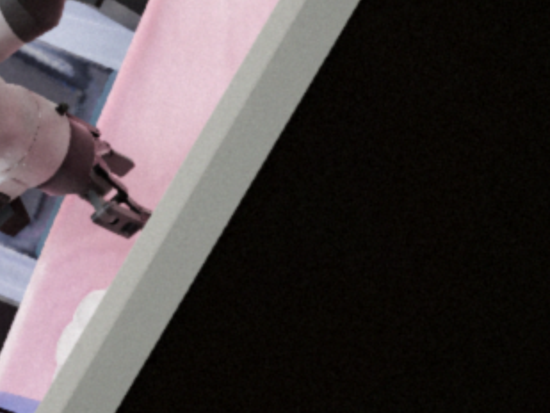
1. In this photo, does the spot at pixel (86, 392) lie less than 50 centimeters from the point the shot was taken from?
No.
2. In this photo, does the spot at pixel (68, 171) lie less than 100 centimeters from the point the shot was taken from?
No.
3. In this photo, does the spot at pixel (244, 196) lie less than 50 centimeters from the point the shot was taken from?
No.
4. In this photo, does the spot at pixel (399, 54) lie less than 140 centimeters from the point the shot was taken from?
Yes.
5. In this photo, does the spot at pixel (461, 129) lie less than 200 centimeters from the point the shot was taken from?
Yes.
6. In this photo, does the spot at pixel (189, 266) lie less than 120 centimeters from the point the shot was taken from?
Yes.
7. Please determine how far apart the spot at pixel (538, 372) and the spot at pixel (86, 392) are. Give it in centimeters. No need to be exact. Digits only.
31
